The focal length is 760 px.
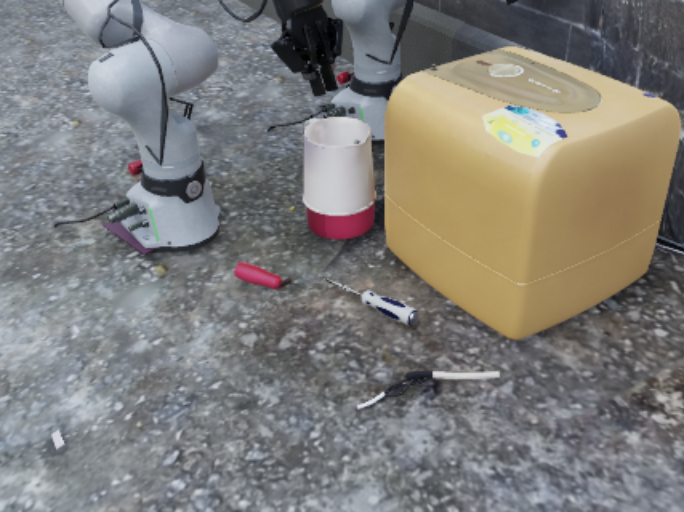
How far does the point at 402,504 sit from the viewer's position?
100.0 cm

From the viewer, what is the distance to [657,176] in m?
1.24

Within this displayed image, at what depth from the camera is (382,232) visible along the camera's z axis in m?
1.55

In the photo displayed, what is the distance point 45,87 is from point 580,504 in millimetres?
1954

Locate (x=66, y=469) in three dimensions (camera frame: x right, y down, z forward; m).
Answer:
(-0.385, 0.299, 1.069)

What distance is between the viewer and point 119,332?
1317 millimetres

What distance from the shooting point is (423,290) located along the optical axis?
138.5 cm

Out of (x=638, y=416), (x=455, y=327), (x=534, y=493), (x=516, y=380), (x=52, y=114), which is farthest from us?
(x=52, y=114)

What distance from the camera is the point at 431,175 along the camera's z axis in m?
1.26

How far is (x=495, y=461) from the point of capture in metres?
1.05

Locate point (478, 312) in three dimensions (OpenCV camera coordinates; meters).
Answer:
(0.230, 0.096, 1.289)

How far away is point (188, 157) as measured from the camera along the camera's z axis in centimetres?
142.3

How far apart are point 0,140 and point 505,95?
1.38m

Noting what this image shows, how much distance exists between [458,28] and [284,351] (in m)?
1.05

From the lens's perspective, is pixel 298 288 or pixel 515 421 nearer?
pixel 515 421

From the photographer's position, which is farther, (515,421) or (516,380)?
(516,380)

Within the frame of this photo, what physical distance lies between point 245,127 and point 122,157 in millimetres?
327
